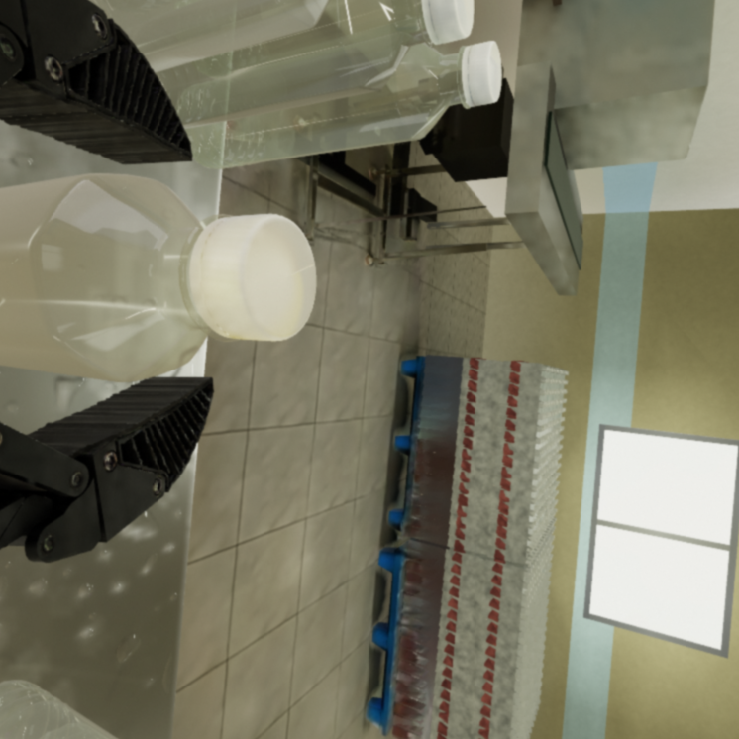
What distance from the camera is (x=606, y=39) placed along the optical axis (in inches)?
57.48

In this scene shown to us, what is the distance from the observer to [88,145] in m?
0.148

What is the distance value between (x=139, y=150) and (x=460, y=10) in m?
0.149

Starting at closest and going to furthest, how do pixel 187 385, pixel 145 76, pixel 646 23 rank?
pixel 145 76, pixel 187 385, pixel 646 23

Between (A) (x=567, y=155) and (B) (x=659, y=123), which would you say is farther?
(A) (x=567, y=155)

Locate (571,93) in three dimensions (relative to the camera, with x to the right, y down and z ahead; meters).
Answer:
(0.617, -0.847, 1.502)

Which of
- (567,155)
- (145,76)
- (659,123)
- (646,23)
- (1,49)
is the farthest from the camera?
(567,155)

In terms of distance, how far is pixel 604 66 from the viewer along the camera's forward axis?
1461 mm

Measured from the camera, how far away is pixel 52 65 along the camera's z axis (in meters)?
0.107

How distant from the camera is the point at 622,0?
144.4cm

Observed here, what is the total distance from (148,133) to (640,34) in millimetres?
1781

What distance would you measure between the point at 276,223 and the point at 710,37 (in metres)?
1.792

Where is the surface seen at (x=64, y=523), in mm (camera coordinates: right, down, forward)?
(-69, 35, 111)

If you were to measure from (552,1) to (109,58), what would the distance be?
1882 millimetres

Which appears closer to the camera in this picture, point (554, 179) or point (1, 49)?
point (1, 49)

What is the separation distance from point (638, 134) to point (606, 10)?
0.383 metres

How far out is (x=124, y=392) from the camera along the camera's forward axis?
0.170 meters

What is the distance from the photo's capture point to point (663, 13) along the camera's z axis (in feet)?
4.578

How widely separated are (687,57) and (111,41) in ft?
5.739

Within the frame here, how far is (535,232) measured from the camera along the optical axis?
5.286 feet

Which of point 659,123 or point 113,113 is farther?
point 659,123

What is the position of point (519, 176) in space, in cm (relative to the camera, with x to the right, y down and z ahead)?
(43.9, -56.5, 143.6)

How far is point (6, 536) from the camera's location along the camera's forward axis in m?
0.100
